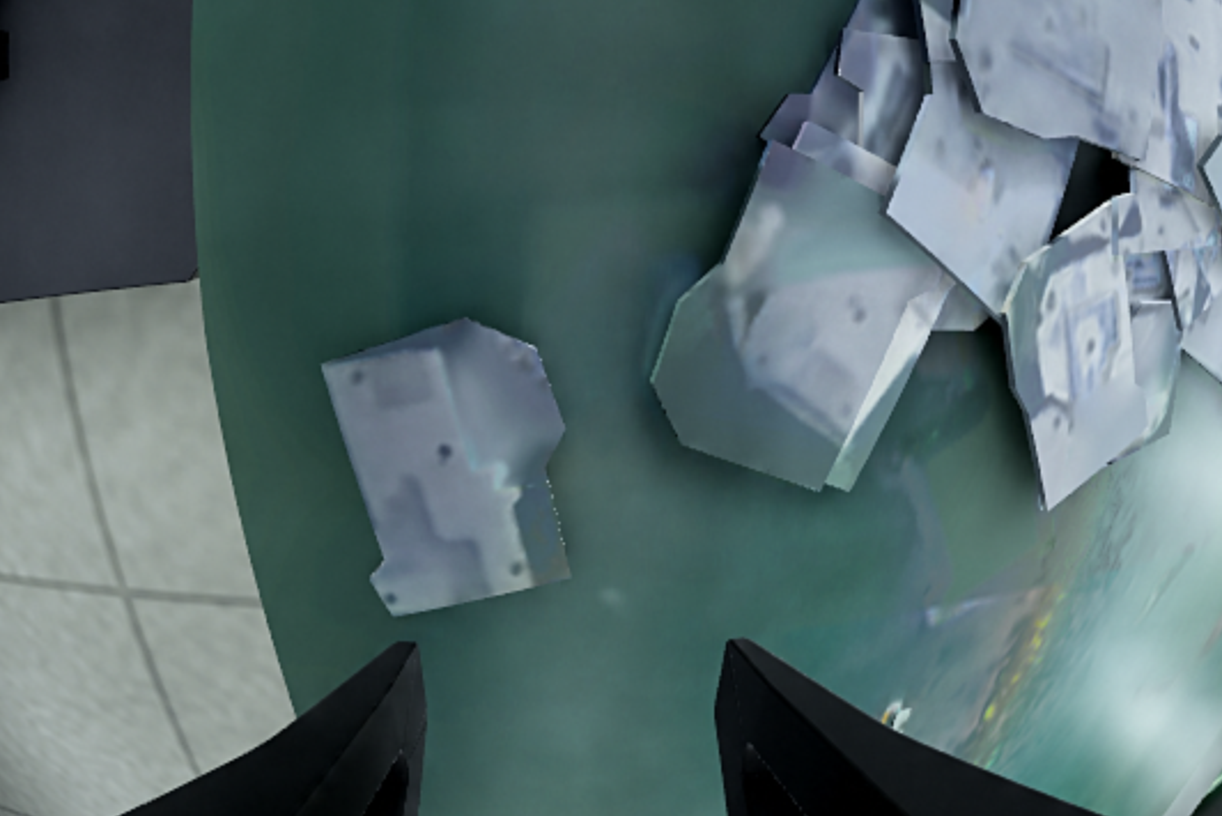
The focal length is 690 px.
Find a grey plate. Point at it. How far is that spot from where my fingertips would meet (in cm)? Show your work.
Where the fingertips would meet: pixel (572, 680), depth ≈ 8.6 cm
Grey plate: pixel (428, 463), depth ≈ 11.2 cm
Ahead = object depth − fingertip depth = 11.2 − 8.6 = 2.6 cm
Right of the fingertips ≈ -2.3 cm
Down from the fingertips ≈ -2.6 cm
Straight-line distance = √(ahead² + right² + down²) = √(2.6² + (-2.3)² + (-2.6)²) = 4.3 cm
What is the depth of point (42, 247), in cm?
55.7
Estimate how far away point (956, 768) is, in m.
0.04
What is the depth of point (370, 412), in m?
0.11
